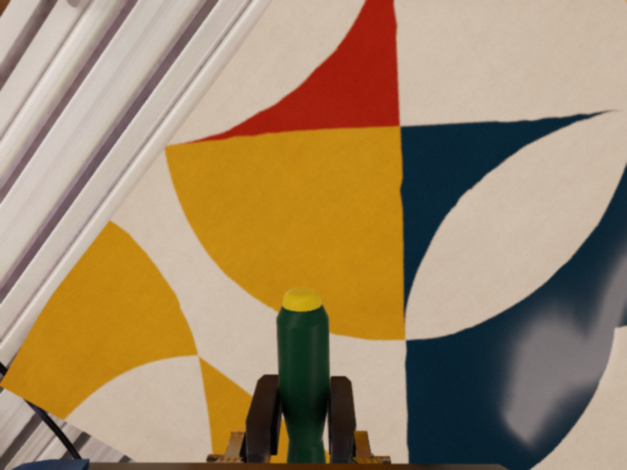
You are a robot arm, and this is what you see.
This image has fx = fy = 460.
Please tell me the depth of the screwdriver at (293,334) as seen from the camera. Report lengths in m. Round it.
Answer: 0.18 m
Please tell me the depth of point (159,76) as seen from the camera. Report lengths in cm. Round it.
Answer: 32 cm
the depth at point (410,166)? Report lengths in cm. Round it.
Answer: 33 cm
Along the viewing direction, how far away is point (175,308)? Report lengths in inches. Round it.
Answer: 14 in
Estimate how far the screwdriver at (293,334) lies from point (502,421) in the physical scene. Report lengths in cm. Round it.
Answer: 28 cm
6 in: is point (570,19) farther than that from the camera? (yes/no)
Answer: Yes
